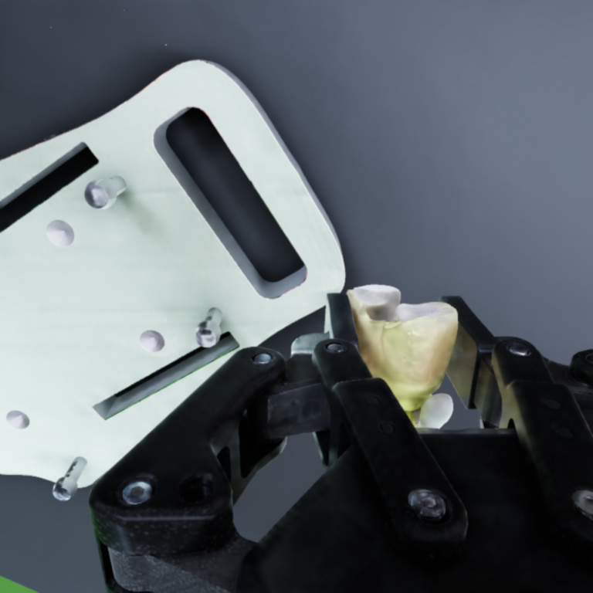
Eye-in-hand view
* **lateral correction for the thick plate @ (130, 264):** left
* **the thick plate @ (130, 264) along-axis offset from the fingertips (inches):** 2.7
